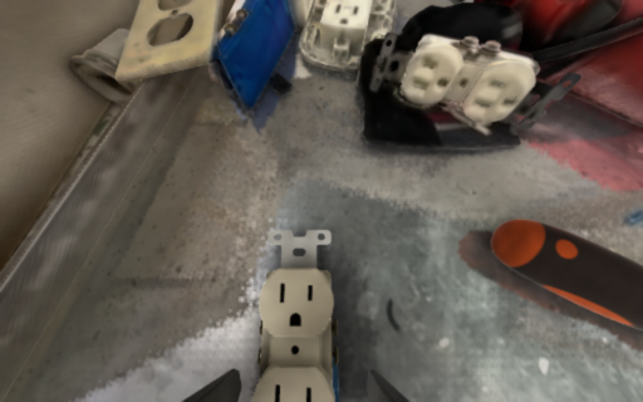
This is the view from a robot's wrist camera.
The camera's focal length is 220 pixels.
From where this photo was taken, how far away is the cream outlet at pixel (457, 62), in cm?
Close to 12.5 centimeters.
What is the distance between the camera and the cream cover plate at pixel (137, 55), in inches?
It's roughly 5.8 inches from the lens.
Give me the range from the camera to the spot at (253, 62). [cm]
14.9 centimeters.
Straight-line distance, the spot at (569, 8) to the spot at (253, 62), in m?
Looks like 0.187 meters.
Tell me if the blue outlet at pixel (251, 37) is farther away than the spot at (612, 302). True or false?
true
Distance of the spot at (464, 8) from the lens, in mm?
Depth: 148 millimeters.
